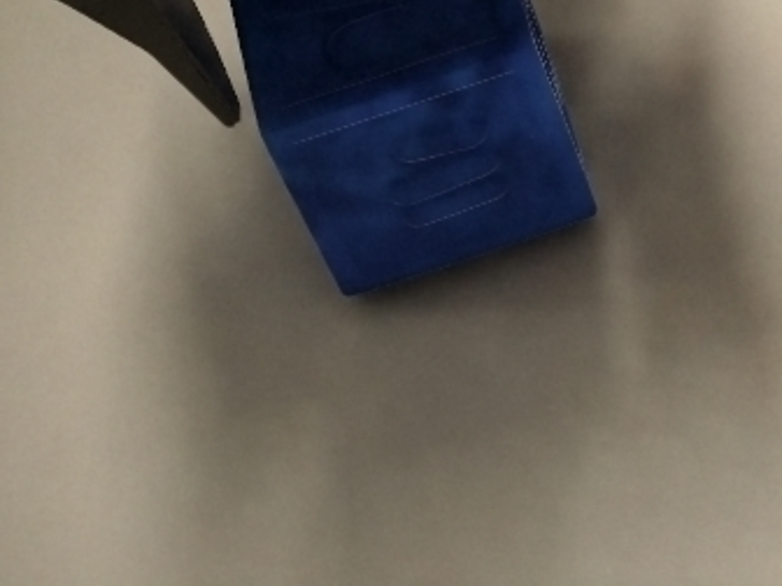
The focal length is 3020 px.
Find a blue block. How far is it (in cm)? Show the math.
Position in the image: (387, 103)
Edge pixels: (258, 131), (544, 36)
Size in pixels = sqrt((544 - 258)^2 + (131 - 36)^2) = 301 px
Actual size: about 6.1 cm
Depth = focal length * actual size / size in pixels = 3020 * 6.1 / 301 = 61.2 cm
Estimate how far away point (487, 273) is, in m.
0.602
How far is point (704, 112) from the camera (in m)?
0.614
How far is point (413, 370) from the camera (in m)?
0.592
